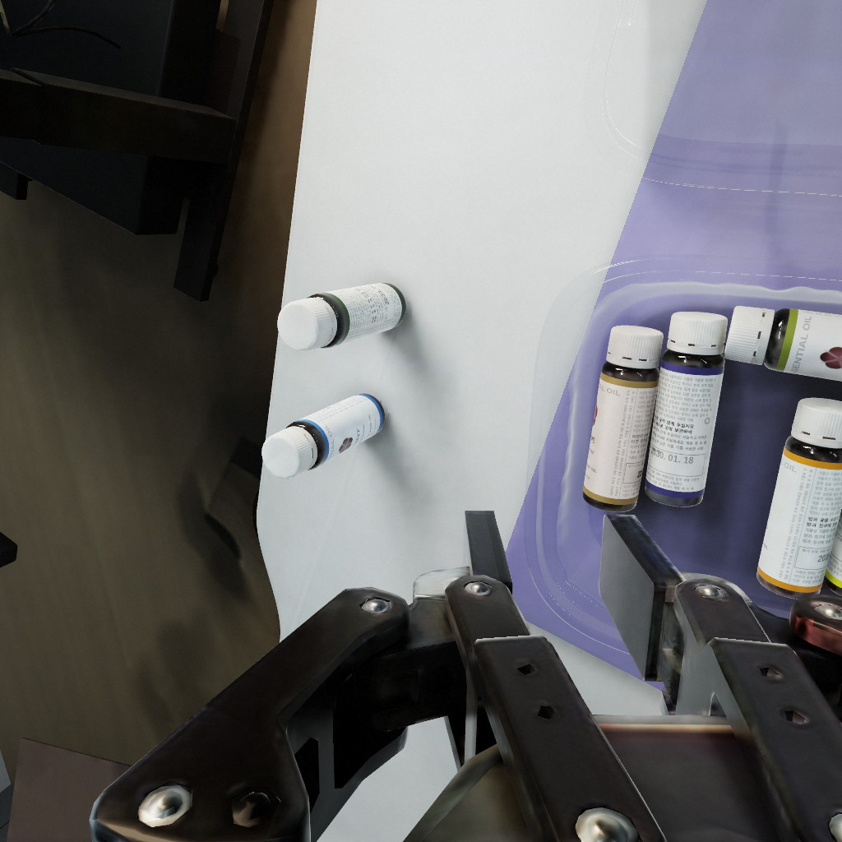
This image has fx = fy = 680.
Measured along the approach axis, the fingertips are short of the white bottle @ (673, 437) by 10.9 cm.
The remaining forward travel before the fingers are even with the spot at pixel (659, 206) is 13.8 cm.
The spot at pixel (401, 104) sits 23.6 cm from the gripper's fingertips.
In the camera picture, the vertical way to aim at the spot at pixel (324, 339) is up.
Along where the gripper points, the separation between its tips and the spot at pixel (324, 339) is 12.7 cm.
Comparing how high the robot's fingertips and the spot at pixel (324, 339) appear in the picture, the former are lower.
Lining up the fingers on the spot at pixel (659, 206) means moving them 6.7 cm to the right and 8.7 cm up.
